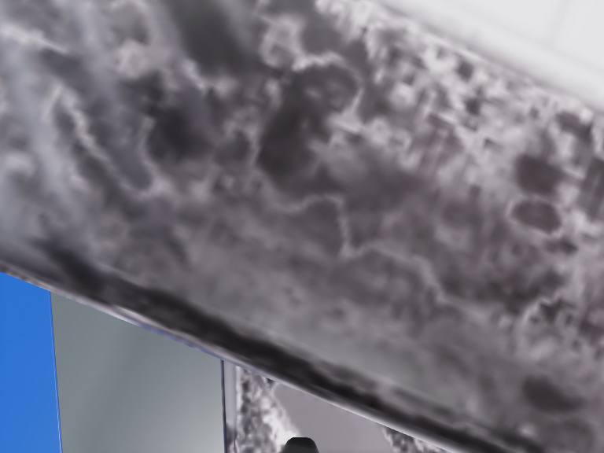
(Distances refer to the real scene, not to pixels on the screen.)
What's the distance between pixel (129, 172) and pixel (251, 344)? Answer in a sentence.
Pixel (129, 172) and pixel (251, 344) are 2.9 cm apart.
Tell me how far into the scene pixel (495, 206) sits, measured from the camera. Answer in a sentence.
Pixel (495, 206) is at a depth of 7.8 cm.
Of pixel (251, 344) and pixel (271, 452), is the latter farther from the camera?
Yes
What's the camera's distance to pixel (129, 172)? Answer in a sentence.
The photo places pixel (129, 172) at a depth of 7.3 cm.
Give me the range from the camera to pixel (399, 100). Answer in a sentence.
In camera coordinates, pixel (399, 100) has a depth of 7.8 cm.
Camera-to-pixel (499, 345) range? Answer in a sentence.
In camera coordinates, pixel (499, 345) has a depth of 7.7 cm.
